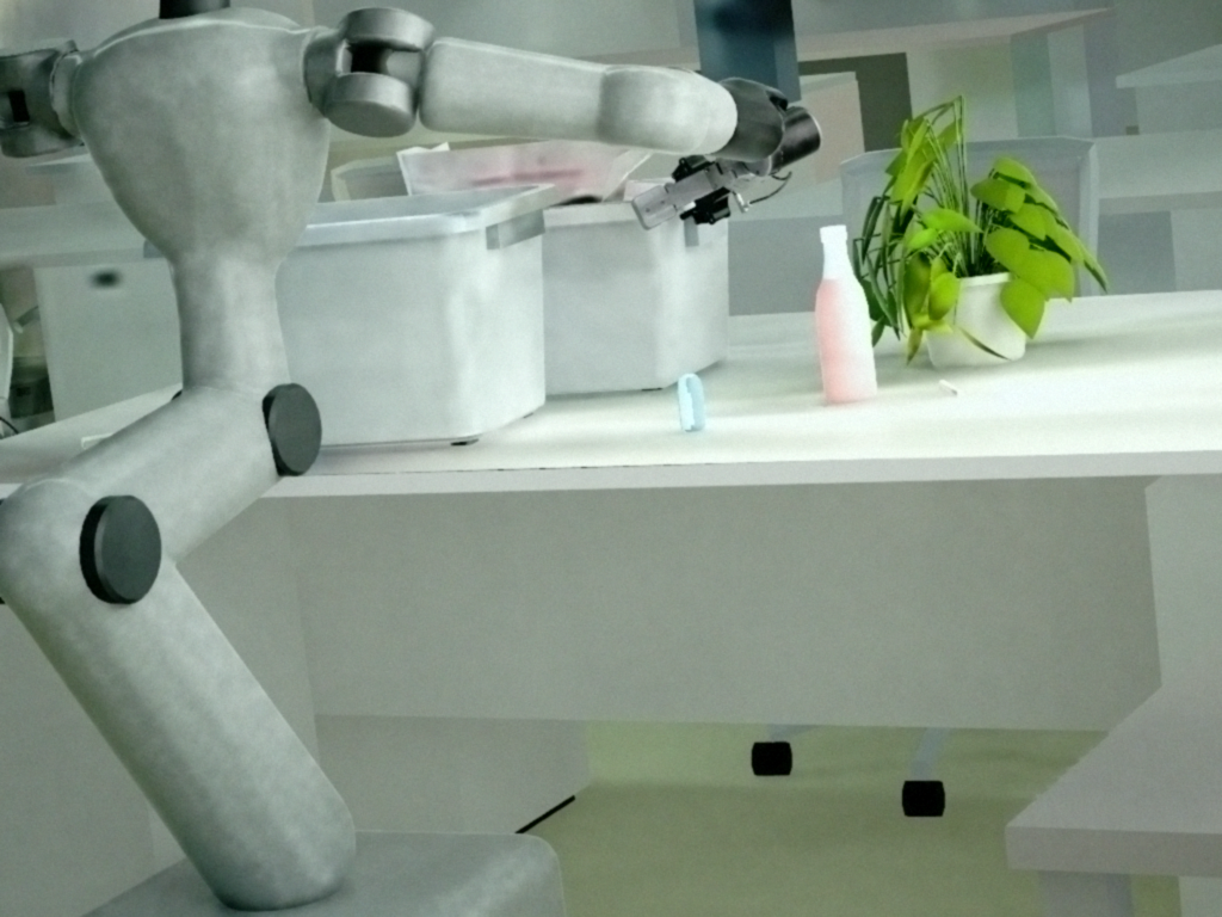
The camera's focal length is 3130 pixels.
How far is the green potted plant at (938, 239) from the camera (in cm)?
391.6
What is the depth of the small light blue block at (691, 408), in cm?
355.4
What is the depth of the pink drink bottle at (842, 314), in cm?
361.3
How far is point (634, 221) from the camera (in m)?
3.851
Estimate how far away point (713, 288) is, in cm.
401.6
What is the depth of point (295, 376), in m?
3.709
